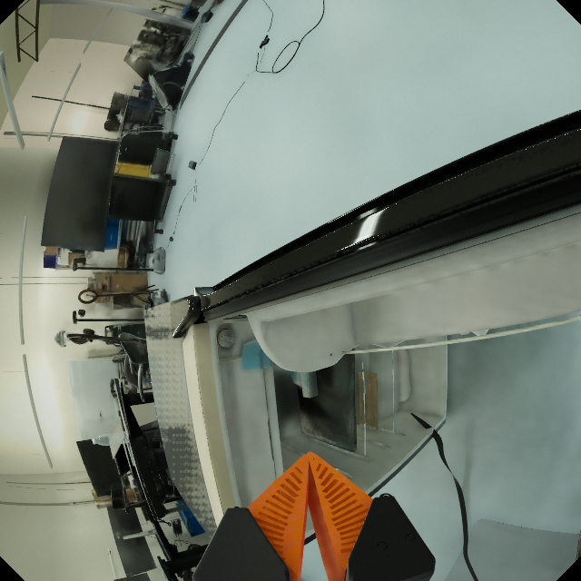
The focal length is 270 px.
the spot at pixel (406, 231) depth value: 4.1in.
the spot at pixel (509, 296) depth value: 7.5in.
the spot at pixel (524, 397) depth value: 22.6in.
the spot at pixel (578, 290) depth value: 5.4in.
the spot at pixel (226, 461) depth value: 11.3in.
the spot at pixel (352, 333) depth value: 13.2in.
